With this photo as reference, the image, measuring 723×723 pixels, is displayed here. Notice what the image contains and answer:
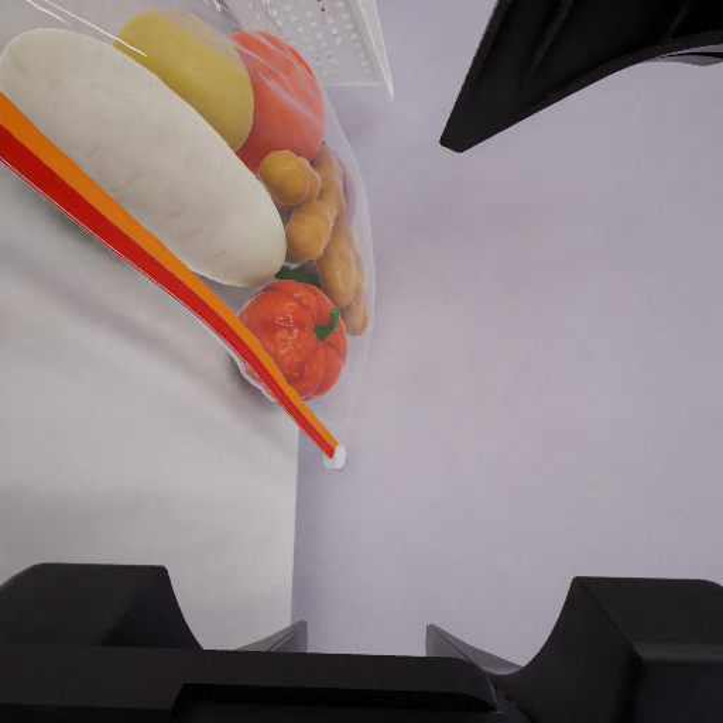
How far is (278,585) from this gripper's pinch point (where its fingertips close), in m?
0.098

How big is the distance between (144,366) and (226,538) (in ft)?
0.318

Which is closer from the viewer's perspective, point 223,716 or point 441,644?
point 223,716

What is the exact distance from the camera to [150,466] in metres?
0.149

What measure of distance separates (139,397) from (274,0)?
329 millimetres

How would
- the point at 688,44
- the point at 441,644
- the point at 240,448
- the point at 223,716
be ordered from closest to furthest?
the point at 223,716, the point at 441,644, the point at 688,44, the point at 240,448

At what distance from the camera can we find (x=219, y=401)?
0.194 m

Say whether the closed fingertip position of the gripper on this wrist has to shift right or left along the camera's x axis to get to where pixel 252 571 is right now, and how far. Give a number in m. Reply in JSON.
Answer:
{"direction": "left", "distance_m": 0.063}

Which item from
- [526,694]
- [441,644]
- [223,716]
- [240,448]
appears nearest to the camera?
[223,716]

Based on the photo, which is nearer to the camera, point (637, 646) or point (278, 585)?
point (637, 646)

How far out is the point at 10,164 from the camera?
0.255 feet

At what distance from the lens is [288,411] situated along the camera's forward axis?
0.575 ft

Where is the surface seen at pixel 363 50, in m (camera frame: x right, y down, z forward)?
(0.002, -0.284, 0.317)

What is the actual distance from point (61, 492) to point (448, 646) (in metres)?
0.133

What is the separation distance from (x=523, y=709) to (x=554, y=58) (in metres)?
0.211

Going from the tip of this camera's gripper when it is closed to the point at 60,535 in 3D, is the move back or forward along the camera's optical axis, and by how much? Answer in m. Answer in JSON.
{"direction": "back", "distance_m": 0.017}

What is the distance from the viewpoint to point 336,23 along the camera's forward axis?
0.292 m

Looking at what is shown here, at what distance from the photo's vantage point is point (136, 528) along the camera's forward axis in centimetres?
13.8

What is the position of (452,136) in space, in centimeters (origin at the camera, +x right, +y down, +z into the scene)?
(4.4, -10.9, 16.8)

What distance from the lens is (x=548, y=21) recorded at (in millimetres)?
139

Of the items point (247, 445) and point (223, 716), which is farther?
point (247, 445)

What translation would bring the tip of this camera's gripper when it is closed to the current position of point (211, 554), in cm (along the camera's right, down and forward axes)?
(-7.5, -1.0, 3.6)

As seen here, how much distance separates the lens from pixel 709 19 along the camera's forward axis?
13.1cm

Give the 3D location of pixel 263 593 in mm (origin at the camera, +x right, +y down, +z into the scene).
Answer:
(-56, 132, 196)

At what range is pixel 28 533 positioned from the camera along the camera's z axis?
0.354 ft

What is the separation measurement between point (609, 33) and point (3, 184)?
233 mm

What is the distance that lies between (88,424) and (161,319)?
5.9 centimetres
